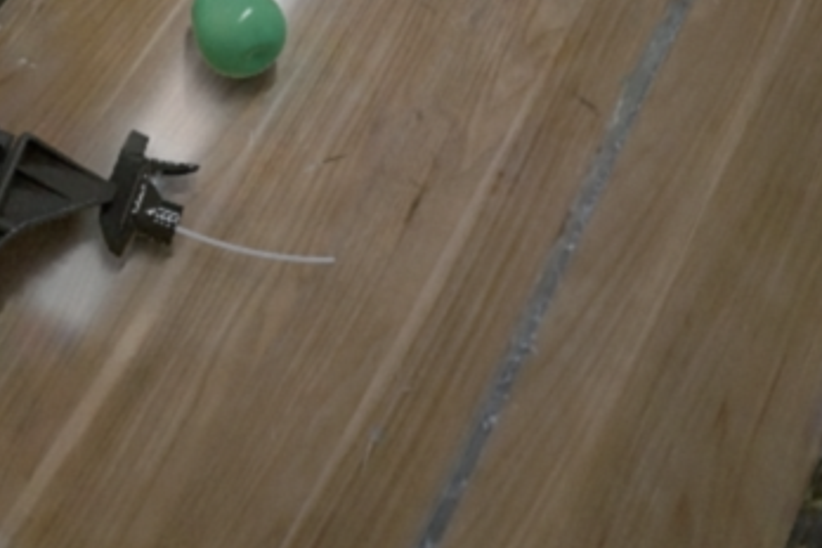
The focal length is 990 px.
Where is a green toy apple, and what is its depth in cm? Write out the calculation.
Position in the image: (237, 5)
Endpoints: (194, 36), (283, 14)
Apparent size = √((283 − 194)² + (36 − 14)²) = 92 px
Actual size ≈ 6.8 cm
Distance from the camera = focal length × actual size / apparent size = 990 × 6.8 / 92 = 73.2 cm
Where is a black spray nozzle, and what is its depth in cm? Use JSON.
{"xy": [135, 211], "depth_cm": 70.6}
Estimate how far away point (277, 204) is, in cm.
76.0
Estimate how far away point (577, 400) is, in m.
0.768
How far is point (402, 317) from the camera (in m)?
0.757
